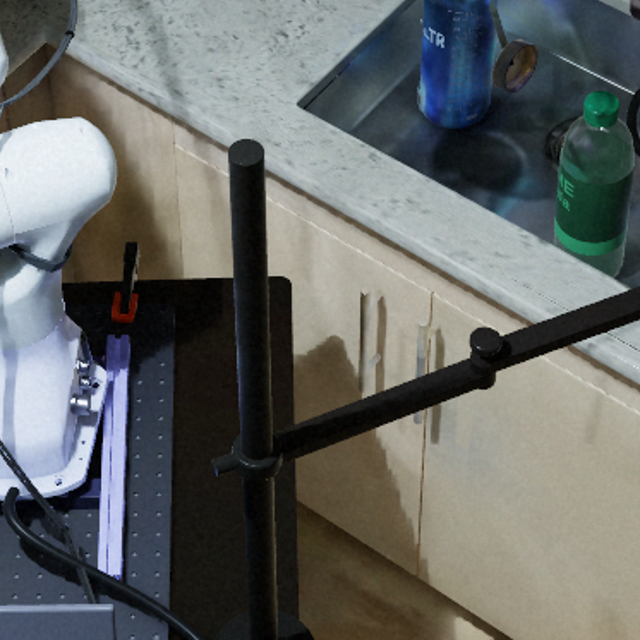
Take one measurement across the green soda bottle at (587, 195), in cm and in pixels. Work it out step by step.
Actual size ~ 8.3 cm
Edges: (557, 193), (629, 199)
Size in the image = sqrt((629 - 557)**2 + (199 - 193)**2) = 72 px
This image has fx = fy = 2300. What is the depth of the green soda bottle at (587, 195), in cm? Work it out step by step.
Depth = focal length * actual size / size in the image = 2300 * 8.3 / 72 = 265.1 cm
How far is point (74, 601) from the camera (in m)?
2.453
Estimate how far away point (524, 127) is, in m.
2.995
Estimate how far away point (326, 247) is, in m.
2.855
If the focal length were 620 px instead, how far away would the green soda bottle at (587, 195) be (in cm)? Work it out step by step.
Depth = focal length * actual size / size in the image = 620 * 8.3 / 72 = 71.5 cm
